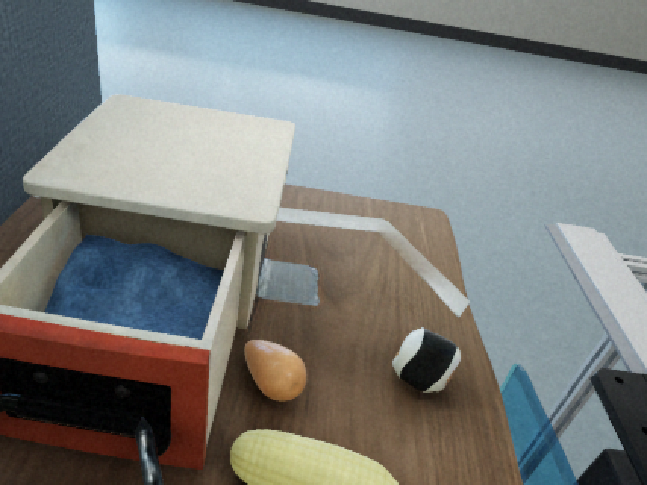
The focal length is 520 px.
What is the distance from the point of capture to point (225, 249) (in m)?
0.34

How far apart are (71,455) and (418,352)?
213 millimetres

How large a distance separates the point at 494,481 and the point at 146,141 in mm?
312

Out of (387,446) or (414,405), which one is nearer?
(387,446)

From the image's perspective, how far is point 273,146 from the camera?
0.39m

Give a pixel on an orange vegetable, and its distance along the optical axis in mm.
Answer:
[279, 376], 310 mm

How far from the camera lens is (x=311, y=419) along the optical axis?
0.32m

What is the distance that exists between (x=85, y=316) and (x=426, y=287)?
0.27m

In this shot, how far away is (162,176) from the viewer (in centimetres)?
32.7

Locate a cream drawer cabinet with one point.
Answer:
[165,162]

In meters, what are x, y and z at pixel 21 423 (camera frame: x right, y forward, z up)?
(-0.158, 0.268, -0.095)

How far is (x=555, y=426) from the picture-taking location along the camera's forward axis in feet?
2.33

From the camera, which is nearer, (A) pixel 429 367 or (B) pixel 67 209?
(B) pixel 67 209

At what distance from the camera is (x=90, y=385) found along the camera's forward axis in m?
0.24

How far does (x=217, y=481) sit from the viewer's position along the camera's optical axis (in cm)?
28.1

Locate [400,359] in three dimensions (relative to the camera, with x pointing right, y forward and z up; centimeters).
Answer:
(5.1, 34.9, -7.8)

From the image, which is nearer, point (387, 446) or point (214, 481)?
point (214, 481)

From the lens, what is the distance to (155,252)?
331 millimetres

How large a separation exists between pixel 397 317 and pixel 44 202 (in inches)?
10.38
